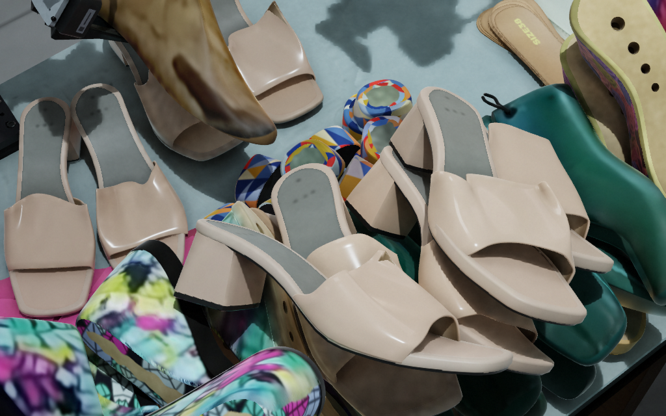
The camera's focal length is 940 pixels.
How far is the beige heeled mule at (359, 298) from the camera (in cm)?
64.9
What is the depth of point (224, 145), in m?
1.004
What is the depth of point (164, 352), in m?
0.645
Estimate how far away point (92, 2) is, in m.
0.808
